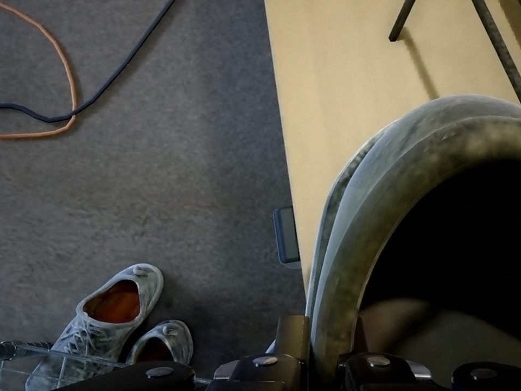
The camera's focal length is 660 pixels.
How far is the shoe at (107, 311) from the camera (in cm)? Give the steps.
Actual span ~ 10.0 cm
Endpoints: (86, 297), (135, 329)
Apparent span = sqrt((135 - 86)**2 + (329 - 297)**2) = 59 px
Depth = focal length * actual span / apparent span = 660 * 10.0 / 59 = 111.9 cm
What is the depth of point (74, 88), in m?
1.189
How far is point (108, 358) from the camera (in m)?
1.053
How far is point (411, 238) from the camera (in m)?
0.178
